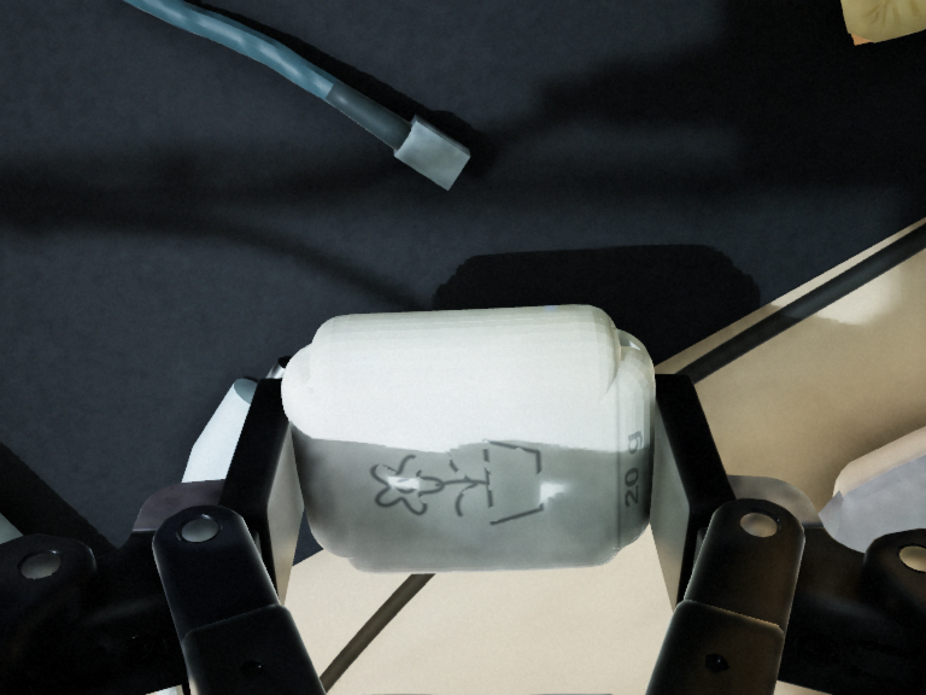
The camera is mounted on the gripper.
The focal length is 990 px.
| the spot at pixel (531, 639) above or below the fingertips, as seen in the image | Below |
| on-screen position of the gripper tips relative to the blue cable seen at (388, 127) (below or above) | Below |
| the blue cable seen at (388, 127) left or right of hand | Left |
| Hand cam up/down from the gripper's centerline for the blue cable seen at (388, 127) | Up |
